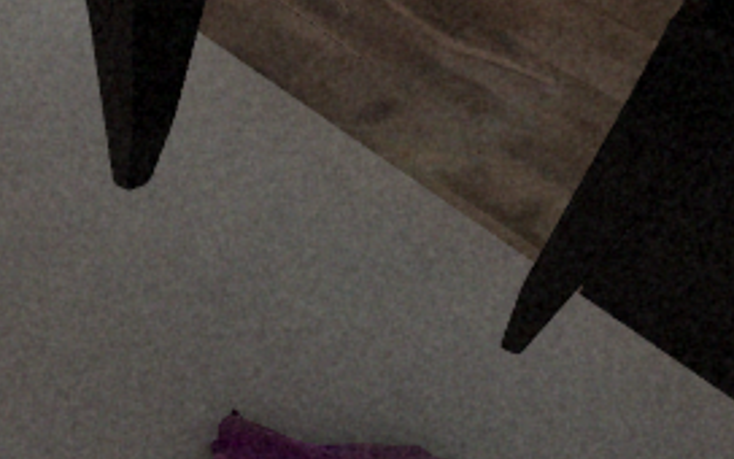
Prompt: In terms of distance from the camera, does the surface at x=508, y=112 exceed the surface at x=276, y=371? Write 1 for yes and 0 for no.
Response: 1

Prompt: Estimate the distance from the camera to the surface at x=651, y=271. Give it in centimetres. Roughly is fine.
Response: Approx. 66 centimetres.

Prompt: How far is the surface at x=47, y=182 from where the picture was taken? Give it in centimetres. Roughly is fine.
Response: Approx. 44 centimetres.

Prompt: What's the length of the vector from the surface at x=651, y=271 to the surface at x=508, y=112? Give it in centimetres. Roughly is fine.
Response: Approx. 100 centimetres.

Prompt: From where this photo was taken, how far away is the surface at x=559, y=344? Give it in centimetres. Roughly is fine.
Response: Approx. 40 centimetres.

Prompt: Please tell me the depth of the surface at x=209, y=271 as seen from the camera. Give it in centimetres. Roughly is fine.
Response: Approx. 41 centimetres.

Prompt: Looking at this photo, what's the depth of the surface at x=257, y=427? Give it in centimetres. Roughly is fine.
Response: Approx. 34 centimetres.

